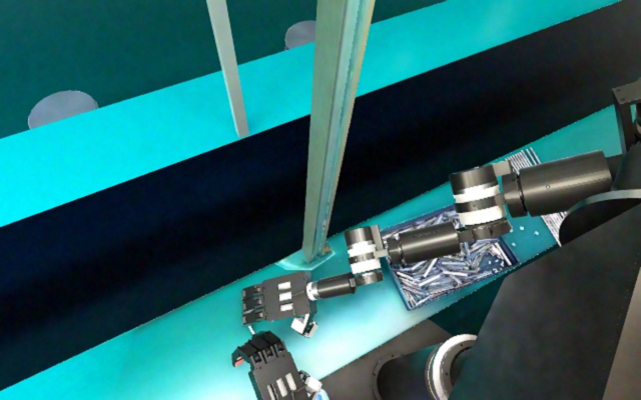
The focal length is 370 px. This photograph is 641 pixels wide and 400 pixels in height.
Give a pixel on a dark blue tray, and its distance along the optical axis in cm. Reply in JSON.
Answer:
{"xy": [484, 265], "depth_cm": 124.0}

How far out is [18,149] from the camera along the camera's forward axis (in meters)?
1.336

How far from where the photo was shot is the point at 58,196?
1.262m

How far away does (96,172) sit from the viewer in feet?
4.307

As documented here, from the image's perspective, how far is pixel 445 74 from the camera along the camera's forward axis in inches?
64.76

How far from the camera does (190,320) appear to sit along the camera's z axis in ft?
3.629

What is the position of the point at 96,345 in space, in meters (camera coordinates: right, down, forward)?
(-0.639, 0.416, 1.063)

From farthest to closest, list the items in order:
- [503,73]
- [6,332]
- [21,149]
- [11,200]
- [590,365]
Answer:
[503,73] > [21,149] > [11,200] > [6,332] > [590,365]

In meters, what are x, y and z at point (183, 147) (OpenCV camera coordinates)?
(-0.508, -0.195, 1.383)

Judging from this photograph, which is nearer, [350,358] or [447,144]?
[350,358]

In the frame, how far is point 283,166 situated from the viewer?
137.5 centimetres

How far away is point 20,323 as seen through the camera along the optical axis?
107.7cm

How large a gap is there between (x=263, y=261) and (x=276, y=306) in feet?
0.883

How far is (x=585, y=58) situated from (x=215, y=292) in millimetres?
1931

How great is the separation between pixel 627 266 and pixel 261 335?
2.665 feet

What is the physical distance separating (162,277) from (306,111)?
2.671 ft

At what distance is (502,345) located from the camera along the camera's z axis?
1.761 feet

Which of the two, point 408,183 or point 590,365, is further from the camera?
point 408,183

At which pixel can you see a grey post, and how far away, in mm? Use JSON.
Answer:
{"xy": [346, 43], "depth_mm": 446}
